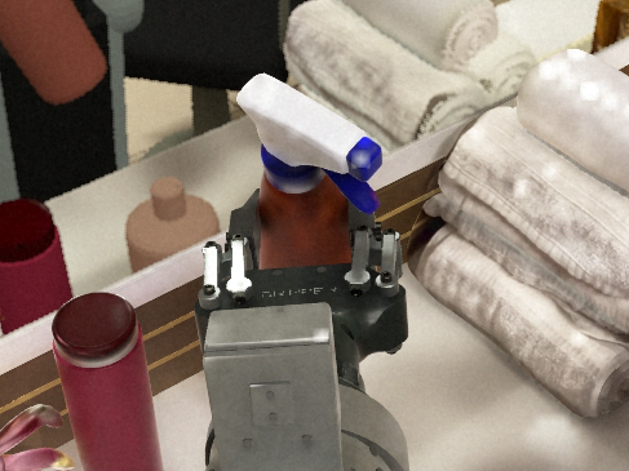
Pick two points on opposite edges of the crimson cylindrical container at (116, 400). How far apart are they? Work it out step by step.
True size ≈ 6.1 cm
Edge pixels: (67, 408), (152, 395)
Size in pixels = √((152 - 67)² + (408 - 395)²) = 86 px
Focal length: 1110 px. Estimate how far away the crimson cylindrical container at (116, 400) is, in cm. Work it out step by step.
Distance from the camera = focal length · true size / size in pixels = 1110 · 6.1 / 86 = 78.7 cm
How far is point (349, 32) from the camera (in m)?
0.86
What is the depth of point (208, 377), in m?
0.34
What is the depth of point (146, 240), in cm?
84.6
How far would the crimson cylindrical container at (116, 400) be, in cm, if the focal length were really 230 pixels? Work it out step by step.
Distance from the camera = focal length · true size / size in pixels = 230 · 6.1 / 86 = 16.3 cm
